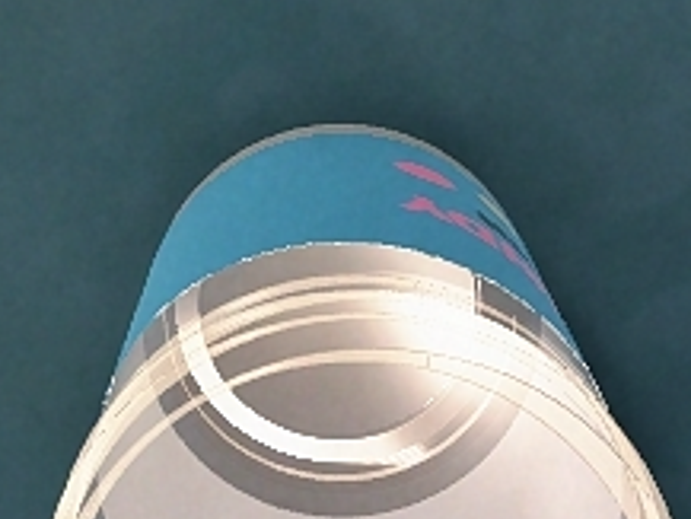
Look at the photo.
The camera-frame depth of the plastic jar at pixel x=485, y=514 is 0.162 m.
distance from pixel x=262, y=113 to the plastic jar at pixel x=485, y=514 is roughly 0.095 m
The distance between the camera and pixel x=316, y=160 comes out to 0.213 m.
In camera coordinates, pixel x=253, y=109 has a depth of 0.243 m.
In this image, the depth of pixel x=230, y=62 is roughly 0.241 m.
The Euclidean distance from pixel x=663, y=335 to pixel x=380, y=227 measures 0.087 m.
